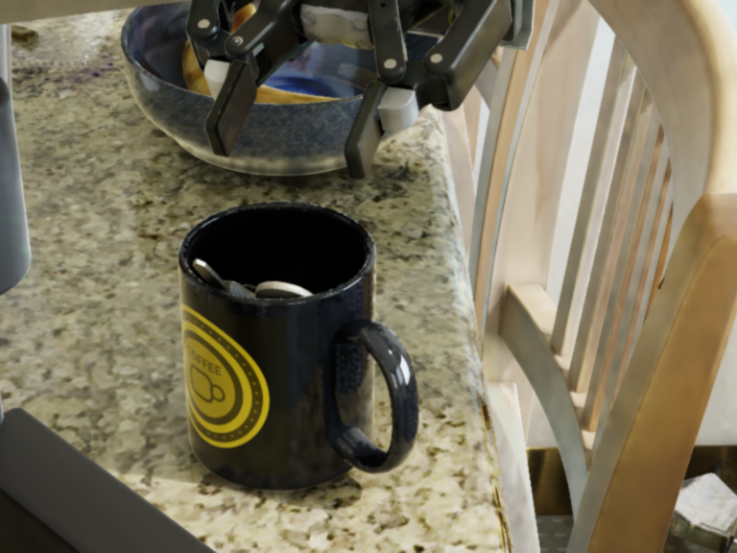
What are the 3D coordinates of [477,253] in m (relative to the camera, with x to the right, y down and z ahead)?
(0.091, -0.019, 1.414)

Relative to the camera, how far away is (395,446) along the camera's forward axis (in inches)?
27.19

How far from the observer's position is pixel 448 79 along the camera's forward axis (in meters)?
0.70

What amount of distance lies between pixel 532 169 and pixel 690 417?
0.45 metres

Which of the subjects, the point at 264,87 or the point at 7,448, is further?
the point at 264,87

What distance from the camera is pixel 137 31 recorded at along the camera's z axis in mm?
1000

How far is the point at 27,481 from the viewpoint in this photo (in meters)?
0.28

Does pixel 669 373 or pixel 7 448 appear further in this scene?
pixel 669 373

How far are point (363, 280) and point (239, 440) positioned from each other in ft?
0.29

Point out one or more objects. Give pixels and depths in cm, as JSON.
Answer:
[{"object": "black mug", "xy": [254, 396], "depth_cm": 69.8}, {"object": "wooden chair", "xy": [613, 395], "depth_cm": 108.1}]

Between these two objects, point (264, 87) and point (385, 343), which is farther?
point (264, 87)

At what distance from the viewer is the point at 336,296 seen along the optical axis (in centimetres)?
68.2

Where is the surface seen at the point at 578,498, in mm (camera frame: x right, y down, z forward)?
(141, 150, 1139)

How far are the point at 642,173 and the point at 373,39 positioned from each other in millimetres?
391

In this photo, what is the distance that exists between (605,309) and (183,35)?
13.53 inches

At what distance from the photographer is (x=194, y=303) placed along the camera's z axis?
2.272ft

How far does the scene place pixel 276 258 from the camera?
75.5 centimetres

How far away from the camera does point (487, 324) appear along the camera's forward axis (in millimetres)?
1333
